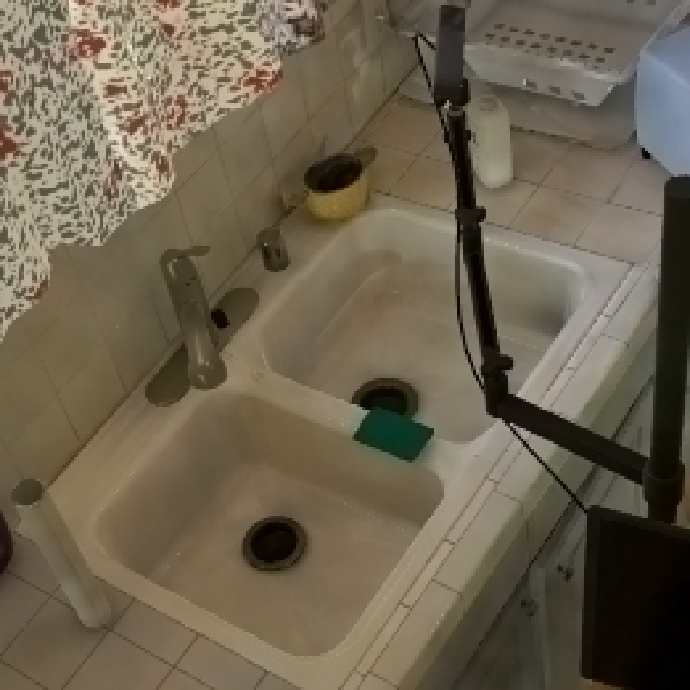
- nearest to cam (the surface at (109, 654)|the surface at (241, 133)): The surface at (109, 654).
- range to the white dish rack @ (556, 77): 2.21 meters.
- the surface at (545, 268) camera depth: 2.05 meters.
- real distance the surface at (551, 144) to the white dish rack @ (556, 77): 0.11 meters.
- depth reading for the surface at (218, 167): 1.99 meters.
